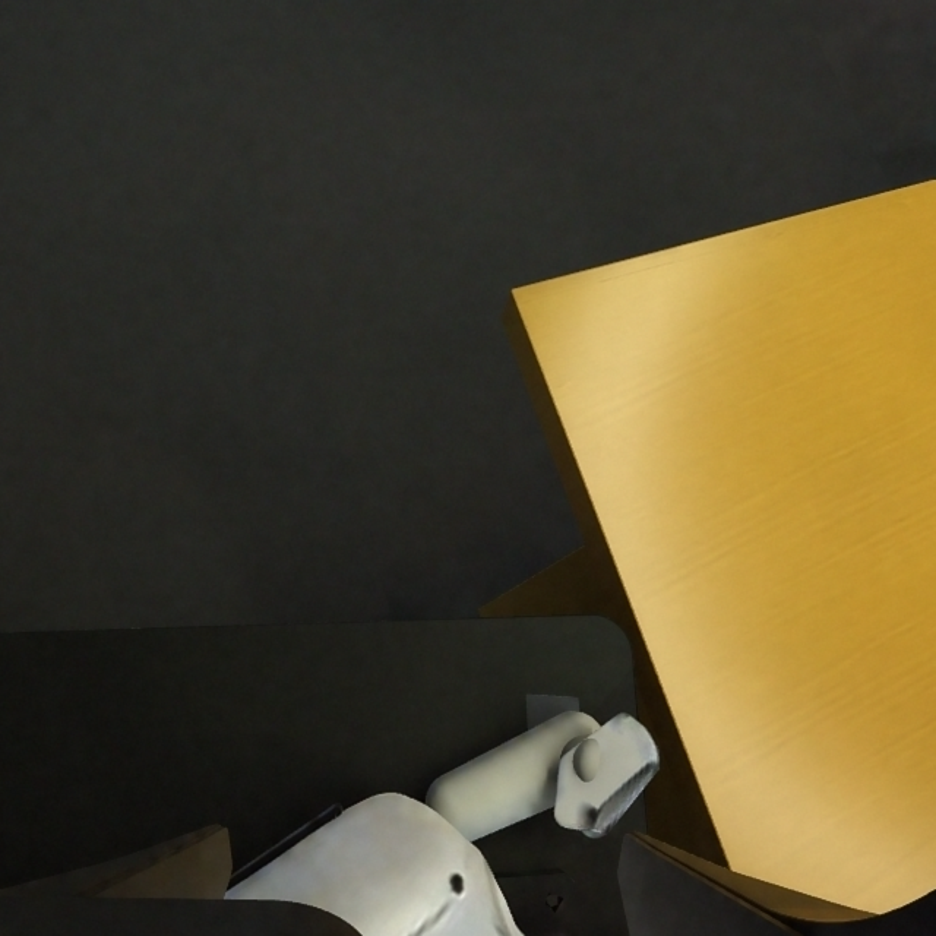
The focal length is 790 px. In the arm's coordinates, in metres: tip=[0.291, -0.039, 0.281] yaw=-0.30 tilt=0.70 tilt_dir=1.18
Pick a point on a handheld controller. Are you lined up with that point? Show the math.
Handheld controller: pixel (525, 777)
Going straight down, the gripper lands at: (394, 738)
Error right in the image ≈ 0.062 m
Error up in the image ≈ -0.014 m
Image right, in the arm's axes = (cos(yaw), sin(yaw)) = (cos(-0.30), sin(-0.30)) = (0.955, -0.296)
Image up, in the arm's axes = (-sin(yaw), cos(yaw)) = (0.296, 0.955)
Move = error right * image right + error up * image up = 0.062 * (0.955, -0.296) + (-0.014) * (0.296, 0.955) = (0.055, -0.032) m
Target = tip + move = (0.291, -0.039) + (0.055, -0.032) = (0.346, -0.071) m
Length of the move = sqrt(0.055^2 + (-0.032)^2) = 0.064 m
Lined up (within 0.02 m)? 0.064 >= 0.02, so no
